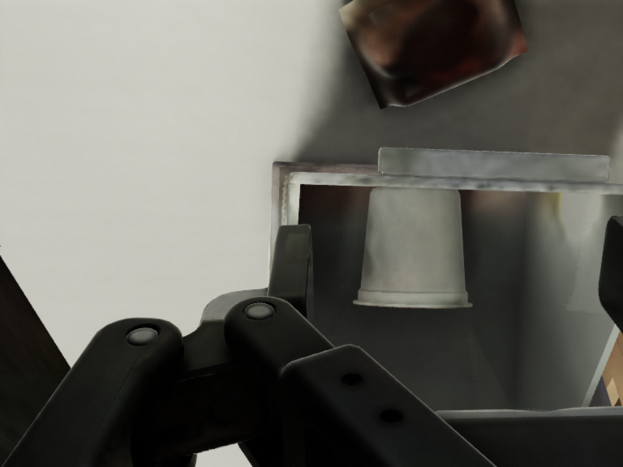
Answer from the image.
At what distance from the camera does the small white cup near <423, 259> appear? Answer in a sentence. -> The distance from the camera to the small white cup near <423, 259> comes out to 26.9 centimetres.
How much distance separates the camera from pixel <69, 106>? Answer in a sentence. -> Pixel <69, 106> appears at a camera distance of 28.2 centimetres.
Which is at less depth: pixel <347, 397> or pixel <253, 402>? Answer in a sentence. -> Weighing pixel <347, 397> against pixel <253, 402> for camera distance, the nearer is pixel <347, 397>.
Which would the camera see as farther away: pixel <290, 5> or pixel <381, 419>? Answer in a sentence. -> Of the two, pixel <290, 5> and pixel <381, 419>, the farther is pixel <290, 5>.
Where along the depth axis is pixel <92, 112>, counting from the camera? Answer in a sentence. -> From where the picture was taken, pixel <92, 112> is about 28.4 centimetres away.
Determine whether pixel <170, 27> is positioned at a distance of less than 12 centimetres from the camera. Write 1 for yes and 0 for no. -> 0
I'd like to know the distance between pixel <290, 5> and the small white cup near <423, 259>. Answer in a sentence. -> Going straight from pixel <290, 5> to the small white cup near <423, 259> covers 10.2 centimetres.
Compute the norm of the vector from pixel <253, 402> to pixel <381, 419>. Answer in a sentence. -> The actual distance between pixel <253, 402> and pixel <381, 419> is close to 3.8 centimetres.
